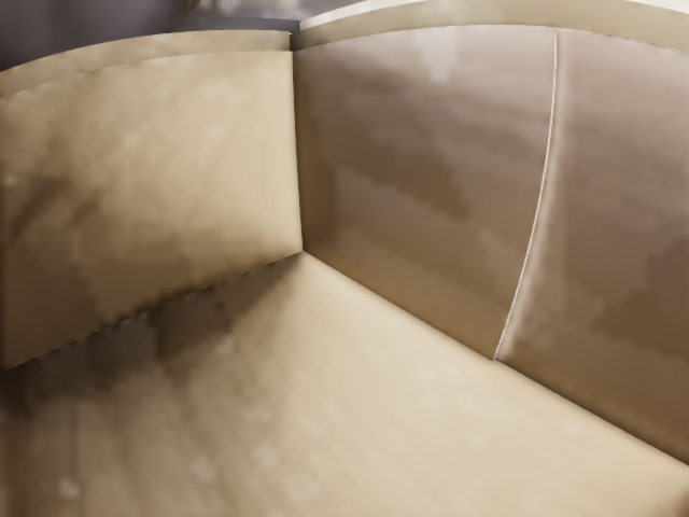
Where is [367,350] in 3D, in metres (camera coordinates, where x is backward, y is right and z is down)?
(-0.470, 0.035, 0.137)

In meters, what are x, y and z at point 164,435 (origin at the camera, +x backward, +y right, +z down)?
(-0.321, -0.226, 0.222)

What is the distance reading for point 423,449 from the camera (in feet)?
1.047

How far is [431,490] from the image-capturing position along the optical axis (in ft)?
0.893

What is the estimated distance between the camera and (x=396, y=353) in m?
0.462

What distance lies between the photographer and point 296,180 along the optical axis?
0.677 metres

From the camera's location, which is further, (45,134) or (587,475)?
(45,134)

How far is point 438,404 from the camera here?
376 millimetres

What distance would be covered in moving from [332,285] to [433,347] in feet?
0.781

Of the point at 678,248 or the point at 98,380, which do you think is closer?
the point at 678,248

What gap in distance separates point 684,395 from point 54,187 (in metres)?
0.921

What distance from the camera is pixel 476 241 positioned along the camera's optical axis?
39.7cm

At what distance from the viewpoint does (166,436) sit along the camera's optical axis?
320mm

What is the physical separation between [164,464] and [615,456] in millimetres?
556

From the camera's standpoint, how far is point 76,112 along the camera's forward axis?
0.343 m

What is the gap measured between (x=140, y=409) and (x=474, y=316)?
19.29 inches

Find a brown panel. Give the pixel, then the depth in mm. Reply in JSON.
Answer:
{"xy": [459, 200], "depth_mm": 398}

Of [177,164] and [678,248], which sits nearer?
[678,248]
